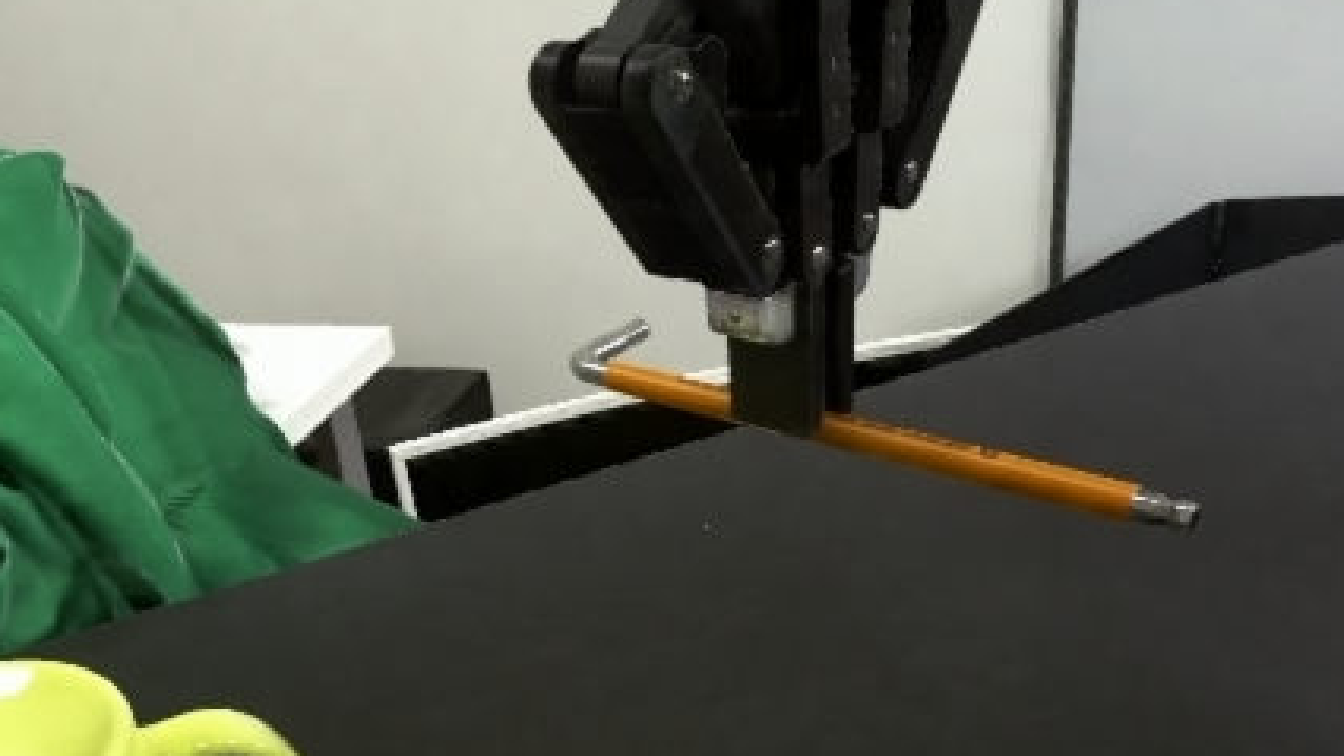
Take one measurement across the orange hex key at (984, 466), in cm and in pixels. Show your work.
Actual span ≈ 8.0 cm
Endpoints: (822, 426), (1198, 520)
Apparent span = √((1198 − 822)² + (520 − 426)²) = 388 px
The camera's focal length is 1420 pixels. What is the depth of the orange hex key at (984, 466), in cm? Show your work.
Distance from the camera = focal length × actual span / apparent span = 1420 × 8.0 / 388 = 29.3 cm
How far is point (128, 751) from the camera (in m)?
0.30
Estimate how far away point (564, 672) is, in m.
0.59
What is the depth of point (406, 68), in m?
1.59
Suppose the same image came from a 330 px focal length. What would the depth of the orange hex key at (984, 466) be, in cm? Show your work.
Distance from the camera = focal length × actual span / apparent span = 330 × 8.0 / 388 = 6.8 cm
